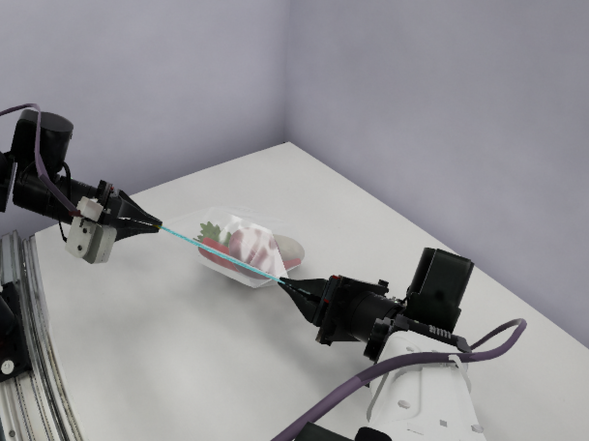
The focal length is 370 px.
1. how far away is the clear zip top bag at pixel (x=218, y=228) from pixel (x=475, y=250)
approx 49.1 centimeters
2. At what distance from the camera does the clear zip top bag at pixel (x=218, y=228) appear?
It's roughly 52.4 centimeters from the lens.
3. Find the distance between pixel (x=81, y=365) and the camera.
Close to 45.4 centimeters.
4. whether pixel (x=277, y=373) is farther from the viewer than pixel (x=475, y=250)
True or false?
False.
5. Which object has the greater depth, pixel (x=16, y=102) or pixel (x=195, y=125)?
Looks like pixel (x=195, y=125).
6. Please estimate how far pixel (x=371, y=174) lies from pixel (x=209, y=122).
Best guess: 41.6 centimeters.
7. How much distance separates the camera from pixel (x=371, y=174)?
The depth is 82.1 centimeters.
